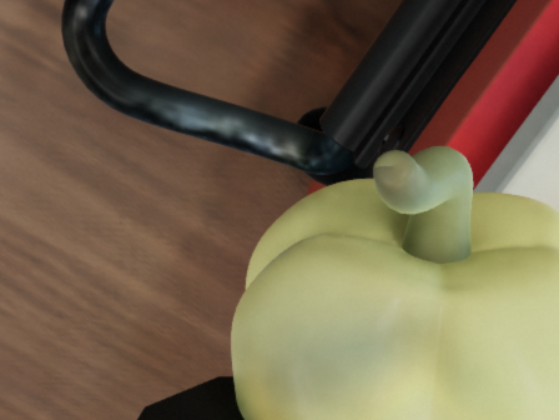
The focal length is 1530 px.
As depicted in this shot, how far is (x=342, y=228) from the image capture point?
17.6 centimetres

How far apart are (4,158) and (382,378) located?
0.205 m

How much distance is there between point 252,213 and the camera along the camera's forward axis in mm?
351

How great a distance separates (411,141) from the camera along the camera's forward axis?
27.0 centimetres

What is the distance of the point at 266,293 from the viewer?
16.5 cm

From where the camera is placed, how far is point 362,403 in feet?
0.525

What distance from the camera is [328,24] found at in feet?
1.089

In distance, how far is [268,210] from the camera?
1.151ft

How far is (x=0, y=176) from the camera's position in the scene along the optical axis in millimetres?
352

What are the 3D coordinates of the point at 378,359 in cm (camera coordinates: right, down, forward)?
(1.0, 1.6, 15.9)

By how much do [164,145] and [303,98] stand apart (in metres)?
0.033

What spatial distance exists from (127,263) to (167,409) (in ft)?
0.611

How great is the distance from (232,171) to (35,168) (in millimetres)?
44

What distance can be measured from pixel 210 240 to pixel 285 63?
4.6 cm

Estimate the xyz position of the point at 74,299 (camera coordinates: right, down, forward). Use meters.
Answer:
(-0.048, 0.021, 0.363)

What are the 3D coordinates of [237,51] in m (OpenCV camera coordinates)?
(-0.009, -0.034, 0.336)

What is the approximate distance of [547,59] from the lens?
0.243m
